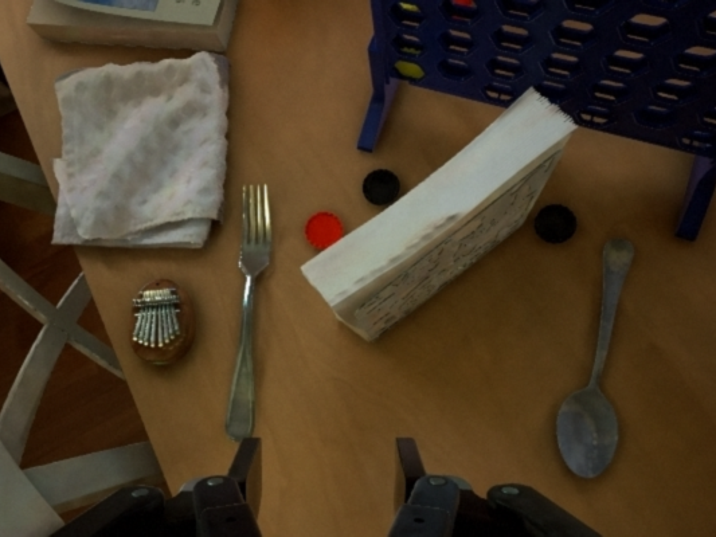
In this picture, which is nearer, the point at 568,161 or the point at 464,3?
the point at 568,161

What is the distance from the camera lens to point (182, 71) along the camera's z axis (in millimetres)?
505

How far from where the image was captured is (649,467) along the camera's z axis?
41.7cm

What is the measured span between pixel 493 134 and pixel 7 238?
140.1cm

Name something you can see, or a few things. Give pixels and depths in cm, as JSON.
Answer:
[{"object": "white cloth", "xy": [108, 175], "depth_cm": 49.0}, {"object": "silver spoon", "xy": [598, 420], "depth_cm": 42.5}, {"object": "white rectangular block", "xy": [539, 177], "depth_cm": 35.4}, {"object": "silver fork", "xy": [242, 391], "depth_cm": 45.7}, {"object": "small brown thumb piano", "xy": [159, 316], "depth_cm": 46.2}, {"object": "black token", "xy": [388, 184], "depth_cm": 48.7}]

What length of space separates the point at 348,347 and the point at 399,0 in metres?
0.254

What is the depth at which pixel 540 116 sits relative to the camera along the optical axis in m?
0.315

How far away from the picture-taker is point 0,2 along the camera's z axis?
1.935 ft

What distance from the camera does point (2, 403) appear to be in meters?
1.263

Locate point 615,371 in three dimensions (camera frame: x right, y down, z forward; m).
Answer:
(0.191, 0.076, 0.436)

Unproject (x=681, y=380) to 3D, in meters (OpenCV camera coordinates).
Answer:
(0.236, 0.082, 0.429)

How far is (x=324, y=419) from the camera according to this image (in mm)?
449

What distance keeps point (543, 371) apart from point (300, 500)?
20.9cm

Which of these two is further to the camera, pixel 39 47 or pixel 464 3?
pixel 39 47

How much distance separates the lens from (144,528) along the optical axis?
14.2cm

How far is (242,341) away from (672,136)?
351mm

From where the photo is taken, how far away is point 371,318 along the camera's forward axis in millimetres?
373
